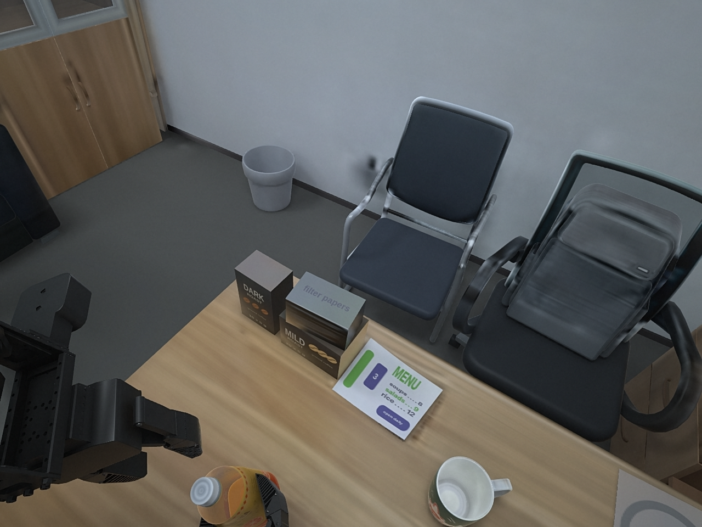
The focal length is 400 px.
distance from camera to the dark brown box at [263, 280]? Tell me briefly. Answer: 0.79 m, roughly.
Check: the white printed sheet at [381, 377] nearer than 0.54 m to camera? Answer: No.
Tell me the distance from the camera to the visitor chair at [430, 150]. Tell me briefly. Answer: Roughly 1.59 m.
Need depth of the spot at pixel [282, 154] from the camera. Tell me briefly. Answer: I'd estimate 2.25 m.
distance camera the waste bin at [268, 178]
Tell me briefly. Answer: Maybe 2.06 m.
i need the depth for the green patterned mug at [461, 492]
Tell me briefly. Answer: 0.70 m, roughly.
